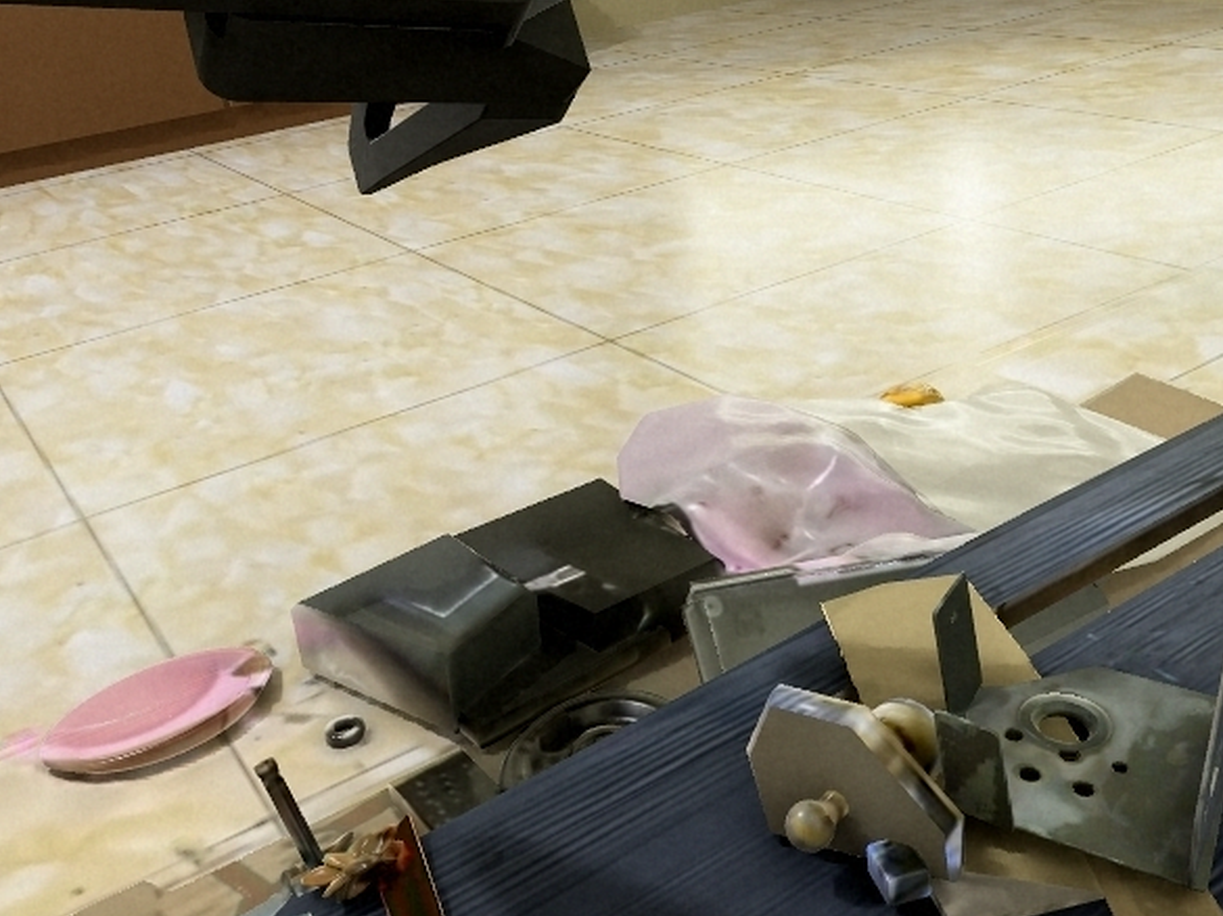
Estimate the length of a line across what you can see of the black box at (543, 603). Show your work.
Real size: about 21.5 cm
Edge pixels: (357, 690), (688, 537)
Apparent size = sqrt((688 - 357)^2 + (690 - 537)^2) = 365 px
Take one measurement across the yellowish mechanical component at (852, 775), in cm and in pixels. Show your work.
Real size: about 4.1 cm
Edge pixels: (829, 696), (891, 907)
Apparent size = sqrt((891 - 829)^2 + (907 - 696)^2) = 220 px
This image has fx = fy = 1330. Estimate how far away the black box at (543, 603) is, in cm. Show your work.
Distance = focal length * real size / apparent size = 1330 * 21.5 / 365 = 78.3 cm
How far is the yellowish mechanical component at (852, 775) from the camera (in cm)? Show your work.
Distance = focal length * real size / apparent size = 1330 * 4.1 / 220 = 24.8 cm
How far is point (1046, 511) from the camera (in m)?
0.395
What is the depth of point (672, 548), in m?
0.820
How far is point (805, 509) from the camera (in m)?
0.835
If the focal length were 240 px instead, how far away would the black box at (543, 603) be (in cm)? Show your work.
Distance = focal length * real size / apparent size = 240 * 21.5 / 365 = 14.1 cm
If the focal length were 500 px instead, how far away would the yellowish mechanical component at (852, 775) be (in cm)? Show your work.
Distance = focal length * real size / apparent size = 500 * 4.1 / 220 = 9.3 cm
